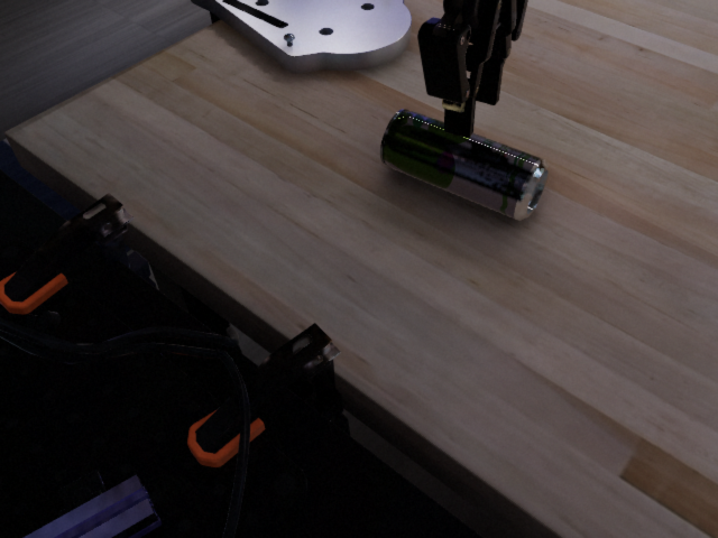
Prompt: How far is the slim drink can @ column 489, row 161 to point column 8, row 128?
Response: roughly 68.1 inches

Prompt: From where this photo was taken, how far away is the slim drink can @ column 489, row 161?
Response: roughly 20.7 inches

Prompt: In terms of distance to the camera, which is greater: point column 8, row 128 or point column 430, row 445?
Response: point column 8, row 128

Prompt: Out of point column 396, row 11 and point column 15, row 79, which one is the farther away?
Response: point column 15, row 79

Prompt: please estimate depth for point column 681, row 47
Response: roughly 28.5 inches

Prompt: What distance separates point column 332, row 391 from the camera?
Response: roughly 17.7 inches

